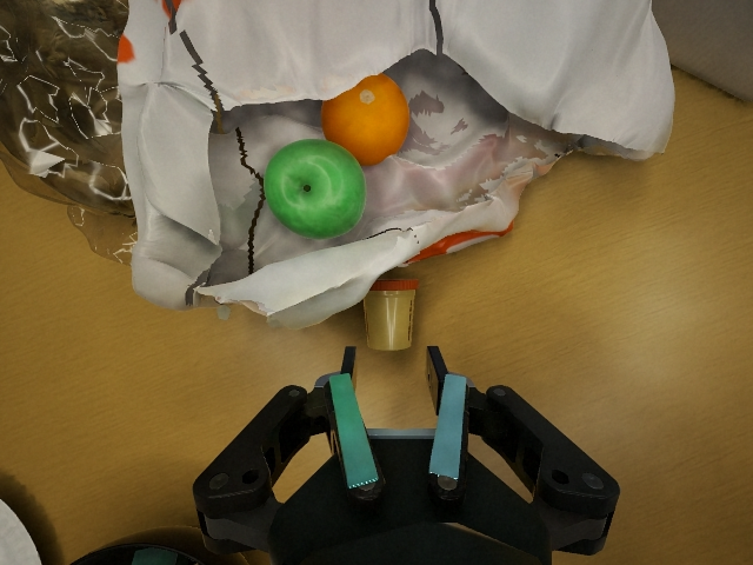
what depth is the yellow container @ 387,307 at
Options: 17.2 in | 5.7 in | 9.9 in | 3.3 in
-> 9.9 in
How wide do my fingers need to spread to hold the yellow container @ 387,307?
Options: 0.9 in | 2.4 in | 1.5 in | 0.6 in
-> 1.5 in
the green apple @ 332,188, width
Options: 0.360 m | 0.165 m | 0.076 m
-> 0.076 m
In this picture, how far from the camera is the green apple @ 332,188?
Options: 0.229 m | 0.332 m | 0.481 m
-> 0.229 m
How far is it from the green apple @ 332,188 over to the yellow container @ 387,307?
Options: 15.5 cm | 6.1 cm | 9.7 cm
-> 9.7 cm
